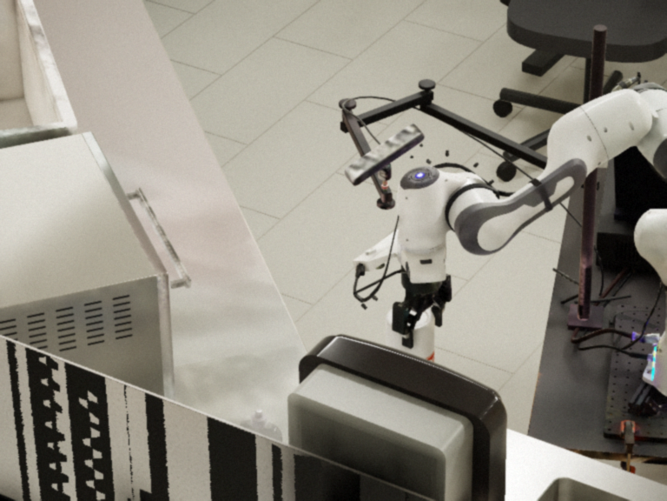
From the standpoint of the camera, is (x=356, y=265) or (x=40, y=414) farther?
(x=356, y=265)

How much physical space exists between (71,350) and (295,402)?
83.4 cm

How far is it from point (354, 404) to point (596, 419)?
1.180 meters

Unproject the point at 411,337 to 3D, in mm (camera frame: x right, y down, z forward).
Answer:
(142, 160, 4305)

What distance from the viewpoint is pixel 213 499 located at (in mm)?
3862

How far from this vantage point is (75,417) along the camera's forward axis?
3950 millimetres

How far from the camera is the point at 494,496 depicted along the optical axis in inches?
144.61

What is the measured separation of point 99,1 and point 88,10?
5.3 centimetres

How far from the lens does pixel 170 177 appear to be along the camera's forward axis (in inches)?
206.46

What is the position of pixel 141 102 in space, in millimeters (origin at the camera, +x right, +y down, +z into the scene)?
(-450, -348, 5525)

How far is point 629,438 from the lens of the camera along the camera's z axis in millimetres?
4559

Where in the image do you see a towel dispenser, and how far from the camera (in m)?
(416, 442), 3.549 m

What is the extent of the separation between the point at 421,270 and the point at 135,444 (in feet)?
2.056

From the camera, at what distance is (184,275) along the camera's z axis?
14.421 ft

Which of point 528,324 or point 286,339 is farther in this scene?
point 528,324

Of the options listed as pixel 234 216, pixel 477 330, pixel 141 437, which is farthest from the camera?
pixel 477 330

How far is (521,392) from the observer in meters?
5.931

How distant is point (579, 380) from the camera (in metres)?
4.798
